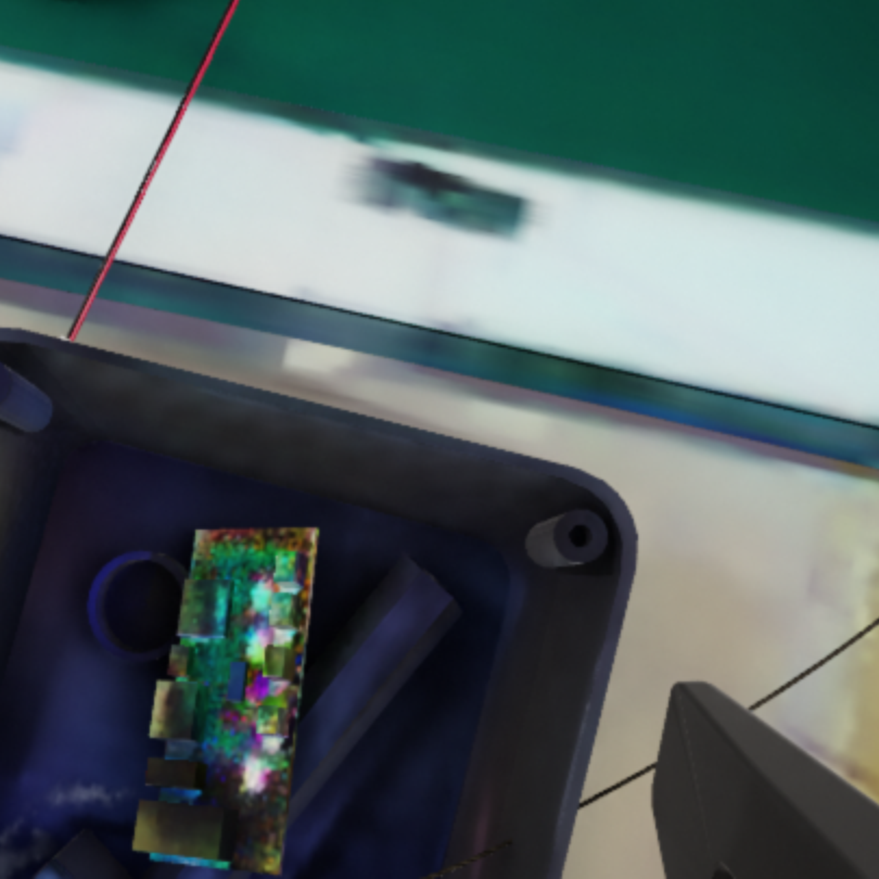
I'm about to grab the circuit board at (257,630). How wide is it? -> Just about 35 mm.
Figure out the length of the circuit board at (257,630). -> About 78 mm, I think.
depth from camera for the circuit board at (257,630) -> Estimated at 301 mm.
